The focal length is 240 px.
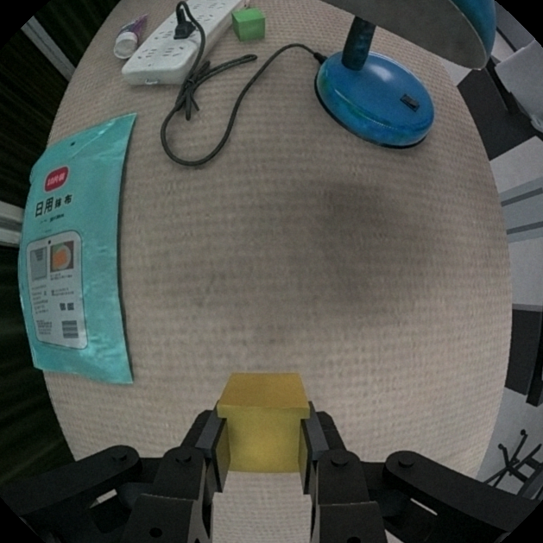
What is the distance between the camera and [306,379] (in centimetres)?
19.4

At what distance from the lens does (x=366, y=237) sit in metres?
0.200

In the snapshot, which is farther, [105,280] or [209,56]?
[209,56]

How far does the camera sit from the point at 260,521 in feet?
0.602

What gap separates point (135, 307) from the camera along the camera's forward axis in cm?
19.4

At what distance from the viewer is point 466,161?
0.679 ft

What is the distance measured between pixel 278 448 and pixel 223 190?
19.0 centimetres

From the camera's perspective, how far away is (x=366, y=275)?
0.198 meters

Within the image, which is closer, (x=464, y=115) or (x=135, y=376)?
(x=135, y=376)

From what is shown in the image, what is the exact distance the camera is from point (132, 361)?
19.1 cm

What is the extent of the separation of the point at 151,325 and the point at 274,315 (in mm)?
109

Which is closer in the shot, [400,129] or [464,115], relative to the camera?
[400,129]

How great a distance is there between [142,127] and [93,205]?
9.9cm

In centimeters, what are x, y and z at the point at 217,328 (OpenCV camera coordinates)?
(-4.4, 4.7, 19.4)

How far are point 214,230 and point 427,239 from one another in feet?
0.655

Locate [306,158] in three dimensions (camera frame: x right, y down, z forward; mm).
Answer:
(31, -102, 202)

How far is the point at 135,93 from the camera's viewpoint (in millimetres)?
203
